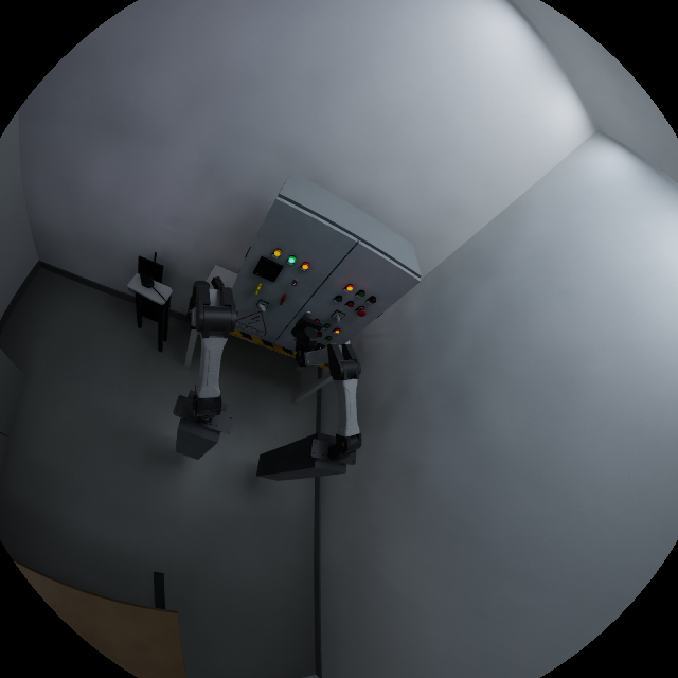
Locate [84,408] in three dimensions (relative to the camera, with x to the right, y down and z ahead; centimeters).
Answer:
(-170.9, 46.5, 121.0)

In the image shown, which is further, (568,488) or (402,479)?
(402,479)

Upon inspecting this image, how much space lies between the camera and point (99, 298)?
61.84 inches

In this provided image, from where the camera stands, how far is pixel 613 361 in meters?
0.586

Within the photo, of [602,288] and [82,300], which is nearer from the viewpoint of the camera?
[602,288]

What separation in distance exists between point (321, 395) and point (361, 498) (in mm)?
1013

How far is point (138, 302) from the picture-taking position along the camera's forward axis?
4.832 feet

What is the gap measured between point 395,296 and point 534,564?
1241 millimetres

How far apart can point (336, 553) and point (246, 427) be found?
3.699ft

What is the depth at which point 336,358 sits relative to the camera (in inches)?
35.32

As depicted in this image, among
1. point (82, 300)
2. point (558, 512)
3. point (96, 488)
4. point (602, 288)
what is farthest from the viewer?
point (82, 300)

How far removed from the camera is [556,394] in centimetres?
76.0

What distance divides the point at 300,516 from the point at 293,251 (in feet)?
6.018

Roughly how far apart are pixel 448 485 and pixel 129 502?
1853 millimetres

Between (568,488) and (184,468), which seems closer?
(568,488)

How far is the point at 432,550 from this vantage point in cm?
93.2

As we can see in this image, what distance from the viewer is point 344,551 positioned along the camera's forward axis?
1.387m

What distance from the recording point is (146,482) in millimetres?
1269

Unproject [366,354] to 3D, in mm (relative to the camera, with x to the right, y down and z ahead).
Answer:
(194, 110, 1941)

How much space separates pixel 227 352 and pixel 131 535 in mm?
1589

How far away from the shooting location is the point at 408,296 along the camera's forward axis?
1.722 m

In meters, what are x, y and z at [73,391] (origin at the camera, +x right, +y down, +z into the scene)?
(-1.814, 0.358, 1.200)

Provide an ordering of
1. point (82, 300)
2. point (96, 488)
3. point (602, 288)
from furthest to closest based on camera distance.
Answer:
point (82, 300)
point (96, 488)
point (602, 288)
